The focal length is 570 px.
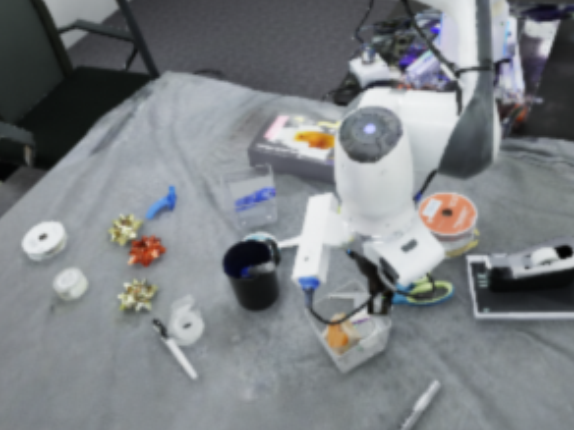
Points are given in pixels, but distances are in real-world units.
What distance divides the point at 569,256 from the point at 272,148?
59.2 cm

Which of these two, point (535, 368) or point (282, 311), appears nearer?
point (535, 368)

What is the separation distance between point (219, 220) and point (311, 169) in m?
0.212

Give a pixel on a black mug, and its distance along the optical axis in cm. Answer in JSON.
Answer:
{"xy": [256, 293], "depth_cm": 94.2}

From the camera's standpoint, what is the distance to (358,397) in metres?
0.870

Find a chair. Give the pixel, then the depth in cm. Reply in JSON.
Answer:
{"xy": [26, 87], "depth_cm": 199.0}

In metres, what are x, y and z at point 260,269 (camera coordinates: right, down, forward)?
(-0.040, 0.083, 0.883)

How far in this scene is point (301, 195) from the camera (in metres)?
1.161

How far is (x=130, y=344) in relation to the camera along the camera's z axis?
995mm

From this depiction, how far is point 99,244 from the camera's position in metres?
1.161

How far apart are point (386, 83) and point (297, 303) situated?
24.25 inches

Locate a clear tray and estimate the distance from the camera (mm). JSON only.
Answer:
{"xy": [358, 352], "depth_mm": 857}

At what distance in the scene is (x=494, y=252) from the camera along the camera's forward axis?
3.271 feet

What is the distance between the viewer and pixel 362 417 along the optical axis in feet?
2.785

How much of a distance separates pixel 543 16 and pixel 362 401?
3.311ft

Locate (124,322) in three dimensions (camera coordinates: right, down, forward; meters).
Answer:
(-0.283, 0.187, 1.026)

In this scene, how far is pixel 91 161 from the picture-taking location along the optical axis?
1337 mm

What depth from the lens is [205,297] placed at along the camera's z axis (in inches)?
40.71

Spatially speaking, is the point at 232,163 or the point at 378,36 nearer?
the point at 232,163

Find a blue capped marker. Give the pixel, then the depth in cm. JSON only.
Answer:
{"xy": [427, 397], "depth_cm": 83.8}

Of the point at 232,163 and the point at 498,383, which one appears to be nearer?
the point at 498,383
